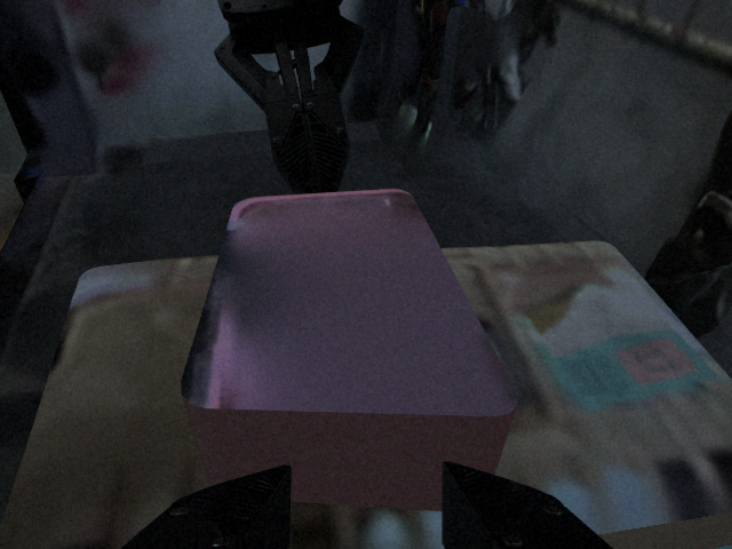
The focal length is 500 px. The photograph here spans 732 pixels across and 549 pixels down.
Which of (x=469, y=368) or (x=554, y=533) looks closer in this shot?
(x=554, y=533)

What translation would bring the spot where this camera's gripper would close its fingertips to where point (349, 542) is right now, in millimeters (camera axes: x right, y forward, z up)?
(-7, 29, -31)

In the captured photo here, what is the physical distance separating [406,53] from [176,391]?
1.866 feet

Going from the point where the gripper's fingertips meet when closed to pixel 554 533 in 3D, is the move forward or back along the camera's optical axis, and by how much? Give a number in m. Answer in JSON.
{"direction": "back", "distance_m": 0.063}

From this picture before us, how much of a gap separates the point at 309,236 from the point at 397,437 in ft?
0.395

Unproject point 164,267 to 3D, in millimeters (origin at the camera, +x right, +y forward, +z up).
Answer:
(-134, 328, 5)

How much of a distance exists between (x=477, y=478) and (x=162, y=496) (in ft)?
0.438

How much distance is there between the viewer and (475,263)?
1.137 feet

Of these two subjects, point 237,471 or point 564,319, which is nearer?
point 237,471

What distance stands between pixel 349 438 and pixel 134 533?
0.316ft

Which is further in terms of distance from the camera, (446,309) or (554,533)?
(446,309)

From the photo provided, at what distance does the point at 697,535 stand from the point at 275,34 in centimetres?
36.3

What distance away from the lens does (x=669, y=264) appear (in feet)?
1.435

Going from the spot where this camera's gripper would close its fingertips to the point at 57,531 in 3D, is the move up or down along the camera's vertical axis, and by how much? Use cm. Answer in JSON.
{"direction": "down", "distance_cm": 2.2}

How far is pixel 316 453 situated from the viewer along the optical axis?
18.8cm

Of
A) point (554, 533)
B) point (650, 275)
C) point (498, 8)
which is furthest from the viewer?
point (498, 8)

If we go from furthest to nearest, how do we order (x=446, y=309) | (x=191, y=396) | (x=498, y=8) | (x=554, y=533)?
(x=498, y=8) → (x=446, y=309) → (x=191, y=396) → (x=554, y=533)

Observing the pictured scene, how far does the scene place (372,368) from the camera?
0.189m

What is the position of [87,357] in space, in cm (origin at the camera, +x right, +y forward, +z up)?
(-14.6, 26.0, -4.4)

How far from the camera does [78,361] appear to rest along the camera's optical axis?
25.8 centimetres

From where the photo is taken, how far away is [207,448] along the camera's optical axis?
18.9 cm

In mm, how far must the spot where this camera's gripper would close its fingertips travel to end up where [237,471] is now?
56

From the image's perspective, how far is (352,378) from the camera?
18.5 centimetres

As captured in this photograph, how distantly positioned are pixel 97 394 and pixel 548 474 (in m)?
0.218

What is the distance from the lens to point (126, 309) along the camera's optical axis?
29.0 centimetres

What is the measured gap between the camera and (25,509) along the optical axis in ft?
0.656

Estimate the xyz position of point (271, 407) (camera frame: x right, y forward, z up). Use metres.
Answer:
(-0.033, 0.173, -0.047)
